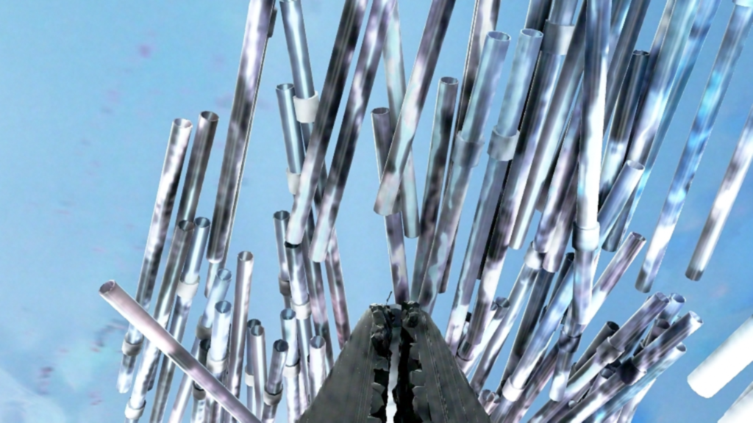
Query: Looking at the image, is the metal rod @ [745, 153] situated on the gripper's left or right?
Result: right
